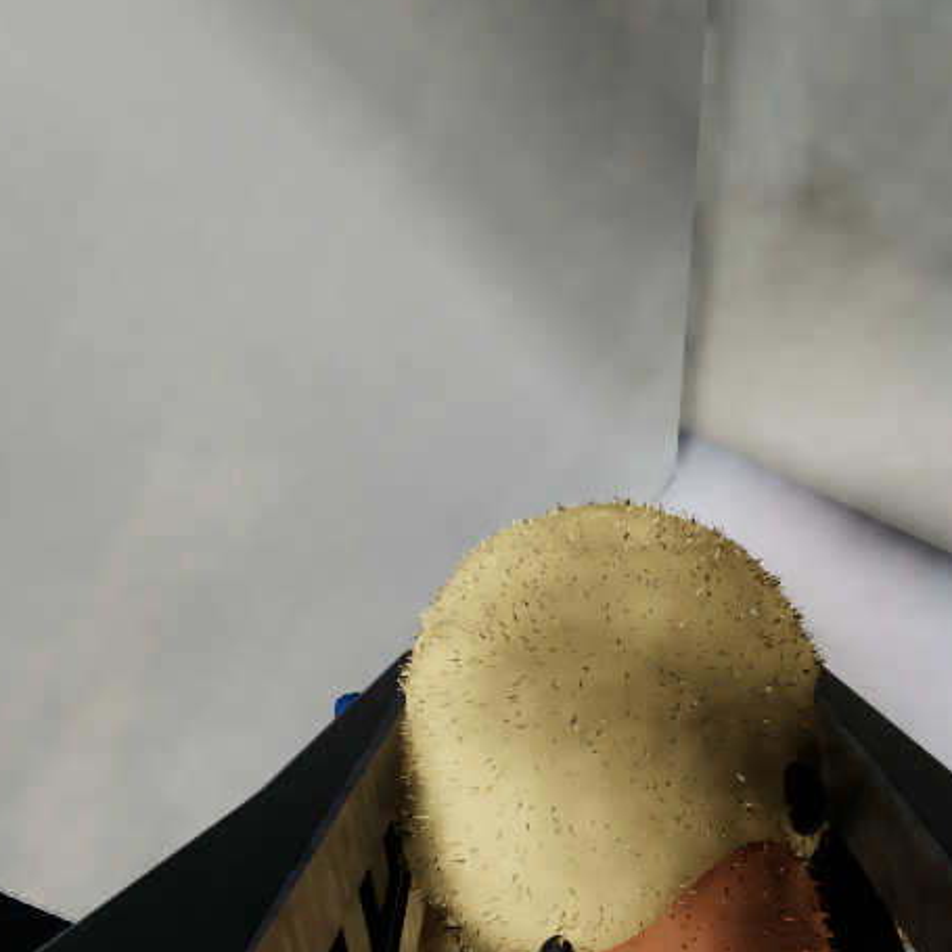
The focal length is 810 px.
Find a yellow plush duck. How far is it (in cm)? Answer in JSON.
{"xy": [668, 712], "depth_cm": 6.7}
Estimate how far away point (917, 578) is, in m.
0.23
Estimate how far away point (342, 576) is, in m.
0.14
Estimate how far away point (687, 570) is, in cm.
7.7
